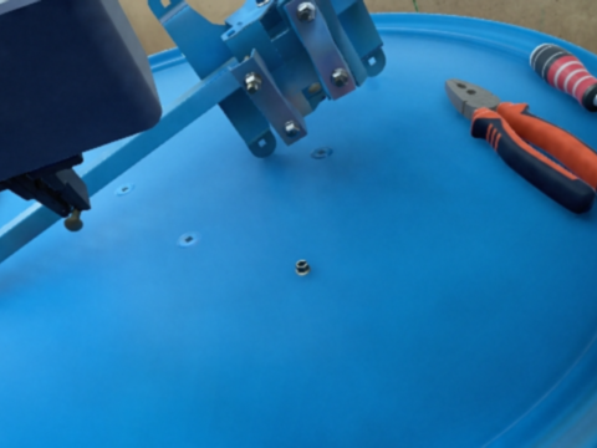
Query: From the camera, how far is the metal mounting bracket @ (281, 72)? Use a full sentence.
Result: The camera sees the metal mounting bracket @ (281, 72) at a depth of 15.4 inches.
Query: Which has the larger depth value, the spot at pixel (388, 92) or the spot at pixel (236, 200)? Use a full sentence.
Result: From the camera's viewpoint, the farther of the spot at pixel (388, 92) and the spot at pixel (236, 200) is the spot at pixel (388, 92).
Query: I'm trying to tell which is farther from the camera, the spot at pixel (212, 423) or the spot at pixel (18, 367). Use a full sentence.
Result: Seen from the camera, of the spot at pixel (212, 423) and the spot at pixel (18, 367) the further one is the spot at pixel (18, 367).
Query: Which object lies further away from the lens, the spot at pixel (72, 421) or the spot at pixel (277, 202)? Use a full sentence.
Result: Between the spot at pixel (277, 202) and the spot at pixel (72, 421), the one that lies farther from the camera is the spot at pixel (277, 202).
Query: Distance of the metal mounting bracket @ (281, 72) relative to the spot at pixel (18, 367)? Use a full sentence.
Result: The distance of the spot at pixel (18, 367) from the metal mounting bracket @ (281, 72) is about 10.5 inches.
